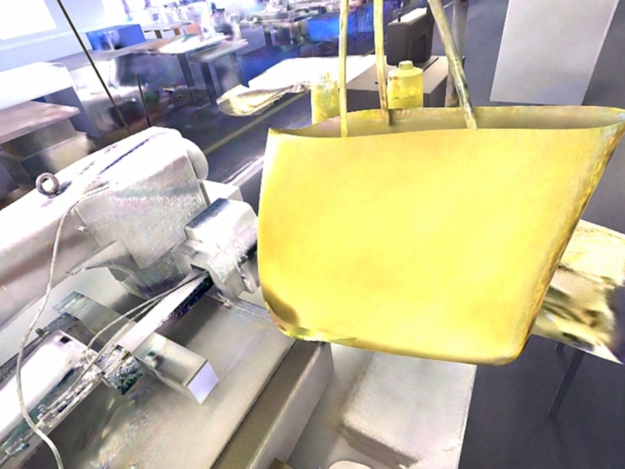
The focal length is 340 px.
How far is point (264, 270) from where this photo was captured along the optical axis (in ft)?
1.83

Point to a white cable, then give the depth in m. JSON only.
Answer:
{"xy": [72, 206], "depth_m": 0.508}

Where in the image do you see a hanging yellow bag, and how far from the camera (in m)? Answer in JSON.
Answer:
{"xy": [449, 203], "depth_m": 0.421}

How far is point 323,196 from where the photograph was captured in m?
0.48

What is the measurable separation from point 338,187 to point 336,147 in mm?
54

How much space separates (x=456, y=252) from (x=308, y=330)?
239 mm

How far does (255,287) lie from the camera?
736 mm

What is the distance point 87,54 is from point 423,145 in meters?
0.74

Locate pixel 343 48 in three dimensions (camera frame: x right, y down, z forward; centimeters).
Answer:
(3.7, -21.9, 40.5)

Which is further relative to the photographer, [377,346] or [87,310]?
[87,310]

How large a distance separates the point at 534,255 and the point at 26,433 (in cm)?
68.6

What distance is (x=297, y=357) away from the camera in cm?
59.4

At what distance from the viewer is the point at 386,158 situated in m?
0.44

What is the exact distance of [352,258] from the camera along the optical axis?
474mm

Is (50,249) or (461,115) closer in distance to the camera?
(461,115)

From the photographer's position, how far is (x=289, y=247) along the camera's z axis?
51.6cm

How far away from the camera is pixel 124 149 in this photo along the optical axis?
0.63 m

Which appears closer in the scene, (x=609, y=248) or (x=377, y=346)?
(x=377, y=346)

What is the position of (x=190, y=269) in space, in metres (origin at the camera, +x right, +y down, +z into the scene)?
(-0.253, 0.073, 0.711)
